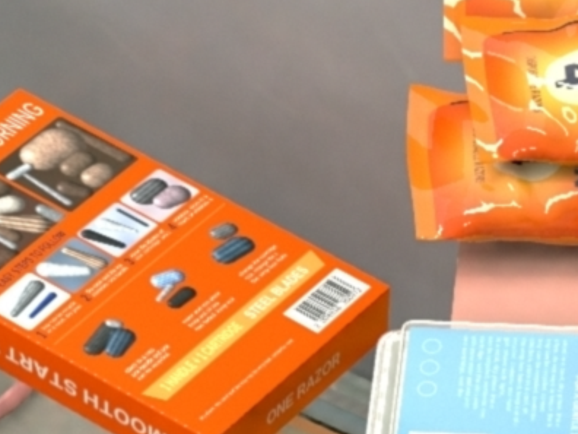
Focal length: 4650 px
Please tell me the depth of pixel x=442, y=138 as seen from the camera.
Approximately 5.1 feet

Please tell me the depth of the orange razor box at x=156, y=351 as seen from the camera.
Approximately 5.3 feet

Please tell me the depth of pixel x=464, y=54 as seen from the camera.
Approximately 5.1 feet

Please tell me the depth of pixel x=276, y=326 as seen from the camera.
Approximately 5.3 feet

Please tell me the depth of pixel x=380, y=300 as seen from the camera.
Approximately 5.4 feet

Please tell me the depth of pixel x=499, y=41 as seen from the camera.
Approximately 5.1 feet

